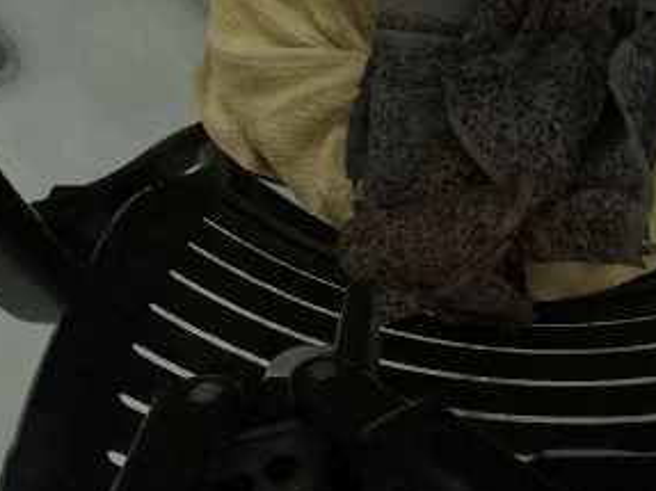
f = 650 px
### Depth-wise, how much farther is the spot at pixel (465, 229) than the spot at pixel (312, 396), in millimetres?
206 mm

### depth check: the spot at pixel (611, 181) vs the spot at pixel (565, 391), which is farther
The spot at pixel (565, 391)

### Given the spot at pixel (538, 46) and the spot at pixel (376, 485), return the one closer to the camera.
The spot at pixel (376, 485)

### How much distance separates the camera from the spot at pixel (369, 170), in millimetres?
369 mm

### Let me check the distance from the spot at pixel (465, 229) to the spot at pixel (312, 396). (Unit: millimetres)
221 mm

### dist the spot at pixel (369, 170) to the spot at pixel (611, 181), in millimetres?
134 mm

